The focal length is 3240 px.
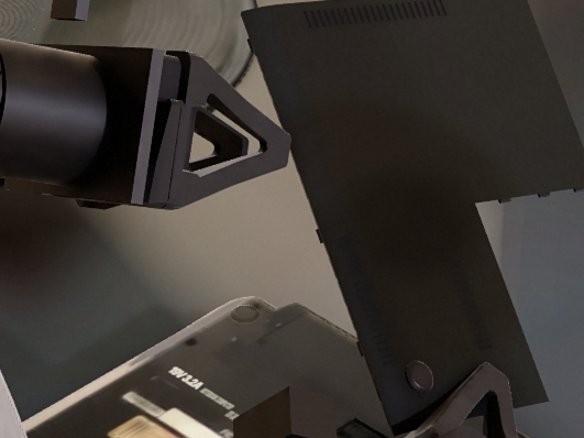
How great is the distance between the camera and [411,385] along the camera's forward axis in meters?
1.452

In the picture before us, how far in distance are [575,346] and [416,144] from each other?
0.319 m

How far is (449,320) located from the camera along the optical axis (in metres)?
1.483

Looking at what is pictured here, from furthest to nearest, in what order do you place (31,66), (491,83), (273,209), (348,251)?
(273,209) > (491,83) > (348,251) > (31,66)

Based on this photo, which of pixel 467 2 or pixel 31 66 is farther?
pixel 467 2

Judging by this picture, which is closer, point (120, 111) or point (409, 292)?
point (120, 111)

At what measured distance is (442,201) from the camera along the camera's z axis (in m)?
1.511

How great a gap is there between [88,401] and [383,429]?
0.154m

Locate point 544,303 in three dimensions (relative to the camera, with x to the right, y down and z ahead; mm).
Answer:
(143, 48, 1834)

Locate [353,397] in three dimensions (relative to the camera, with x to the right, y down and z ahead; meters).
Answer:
(0.032, 0.093, 1.681)

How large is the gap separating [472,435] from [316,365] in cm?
31.3

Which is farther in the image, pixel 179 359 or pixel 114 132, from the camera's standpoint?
pixel 179 359

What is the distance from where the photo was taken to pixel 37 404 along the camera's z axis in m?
1.740

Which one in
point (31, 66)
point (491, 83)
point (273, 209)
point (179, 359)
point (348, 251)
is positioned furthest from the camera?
point (273, 209)

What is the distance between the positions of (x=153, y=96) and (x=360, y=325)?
169 millimetres

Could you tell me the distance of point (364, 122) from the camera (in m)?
1.500

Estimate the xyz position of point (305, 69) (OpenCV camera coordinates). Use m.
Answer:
(0.006, -0.069, 1.491)

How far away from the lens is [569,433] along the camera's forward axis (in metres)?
1.730

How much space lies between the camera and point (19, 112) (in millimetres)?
1337

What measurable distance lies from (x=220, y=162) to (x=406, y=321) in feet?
0.366

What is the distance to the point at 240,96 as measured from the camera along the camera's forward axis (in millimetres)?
1406

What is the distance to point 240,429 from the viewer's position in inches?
55.37

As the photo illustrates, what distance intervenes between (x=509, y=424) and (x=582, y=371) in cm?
31.6
